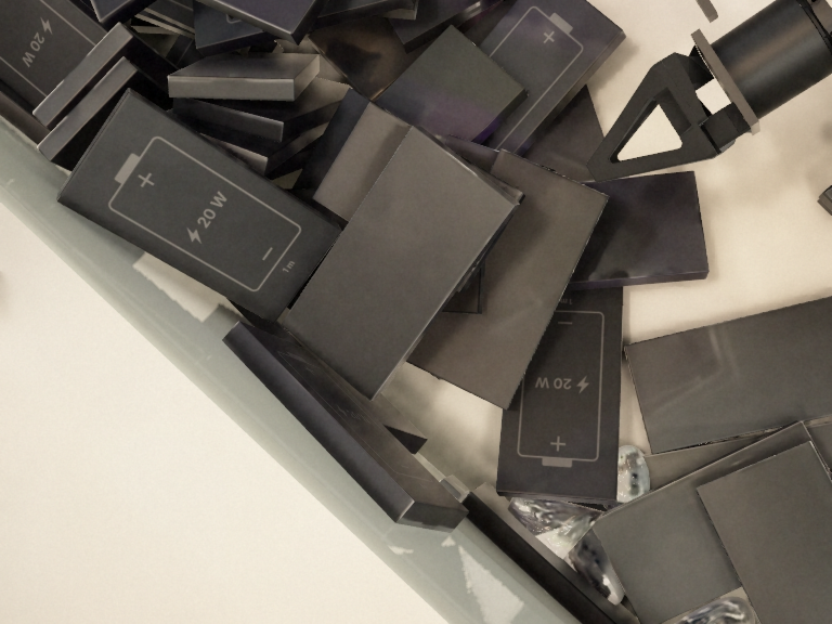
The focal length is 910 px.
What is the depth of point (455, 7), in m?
0.797
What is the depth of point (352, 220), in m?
0.678
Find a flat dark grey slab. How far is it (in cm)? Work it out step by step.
Location: (399, 234)
Endpoints: (322, 360), (467, 163)
Apparent span = √((467 − 322)² + (360 − 163)²) = 245 px
Physical span ≈ 19.0 cm
Distance = focal length × physical span / apparent span = 910 × 19.0 / 245 = 70.6 cm
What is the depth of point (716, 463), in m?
0.731
